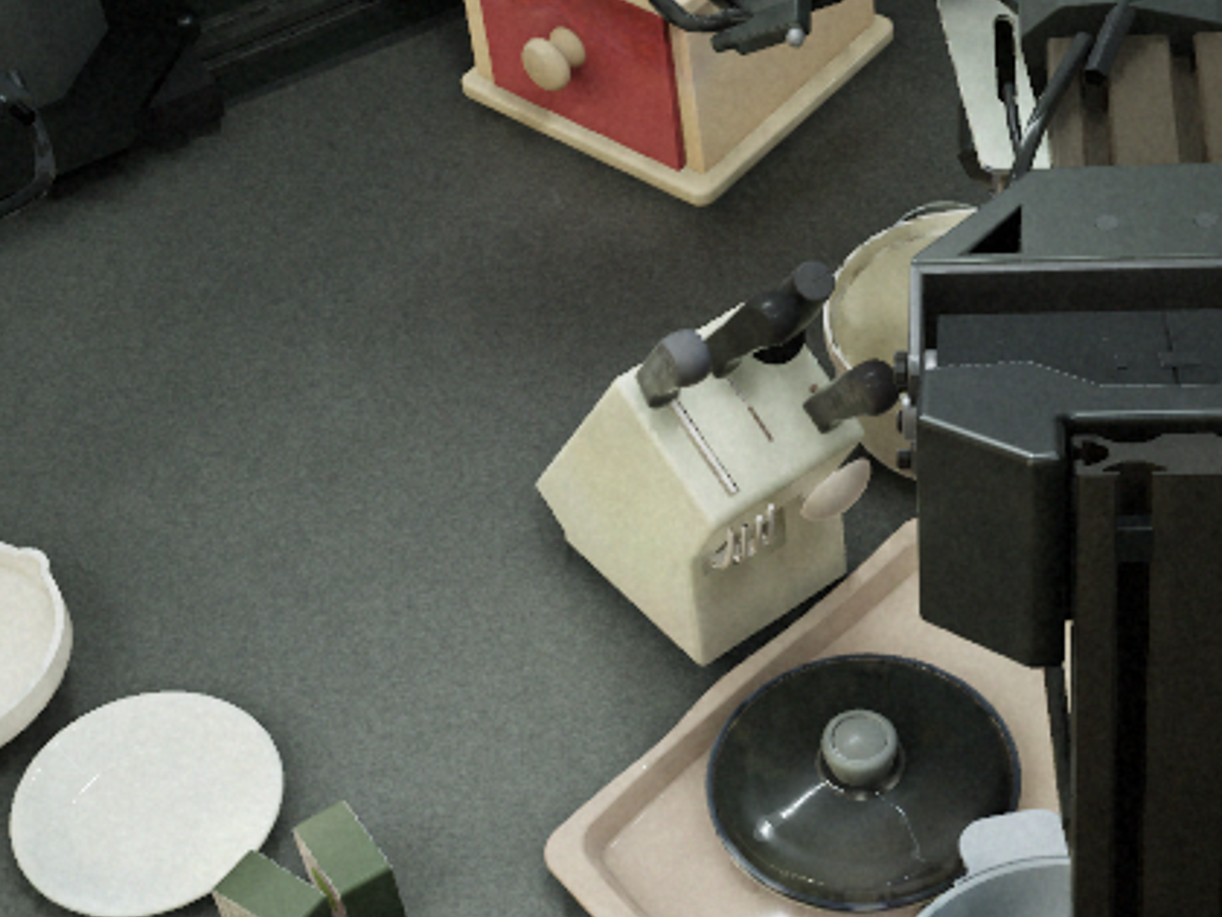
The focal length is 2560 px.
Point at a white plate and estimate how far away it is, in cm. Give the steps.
Pixel: (205, 772)
Edge pixels: (12, 804), (279, 804)
Apparent size = 279 - 12 = 267 px
Actual size ≈ 10.2 cm
Depth = focal length * actual size / apparent size = 2560 * 10.2 / 267 = 97.8 cm
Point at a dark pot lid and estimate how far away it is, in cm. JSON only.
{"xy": [848, 816], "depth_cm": 91.4}
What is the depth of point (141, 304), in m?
1.139
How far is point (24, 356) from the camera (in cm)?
112.3
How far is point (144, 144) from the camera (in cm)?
118.9
